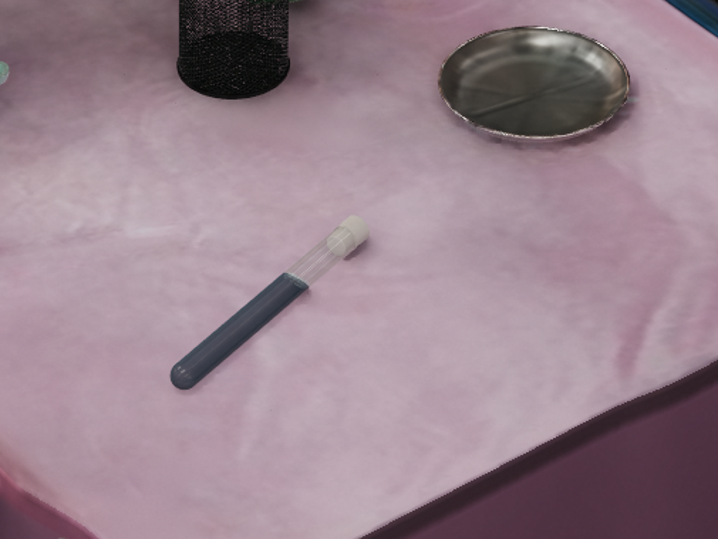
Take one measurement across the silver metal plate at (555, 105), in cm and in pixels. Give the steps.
True span ≈ 14.0 cm
Edges: (437, 83), (630, 83)
Apparent span = 630 − 437 = 193 px
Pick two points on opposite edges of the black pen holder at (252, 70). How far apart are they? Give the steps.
True span ≈ 8.0 cm
Edges: (179, 12), (288, 12)
Apparent span = 288 − 179 = 109 px
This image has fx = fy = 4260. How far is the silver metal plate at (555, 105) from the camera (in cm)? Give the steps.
Depth = focal length × true span ÷ apparent span = 4260 × 14.0 ÷ 193 = 309.0 cm
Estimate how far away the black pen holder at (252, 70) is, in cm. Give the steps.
Depth = focal length × true span ÷ apparent span = 4260 × 8.0 ÷ 109 = 312.7 cm
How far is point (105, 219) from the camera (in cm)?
299.1
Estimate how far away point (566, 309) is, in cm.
289.6
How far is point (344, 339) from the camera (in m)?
2.876
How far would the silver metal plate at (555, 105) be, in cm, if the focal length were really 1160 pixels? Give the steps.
Depth = focal length × true span ÷ apparent span = 1160 × 14.0 ÷ 193 = 84.1 cm
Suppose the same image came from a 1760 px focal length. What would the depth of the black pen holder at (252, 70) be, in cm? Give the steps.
Depth = focal length × true span ÷ apparent span = 1760 × 8.0 ÷ 109 = 129.2 cm
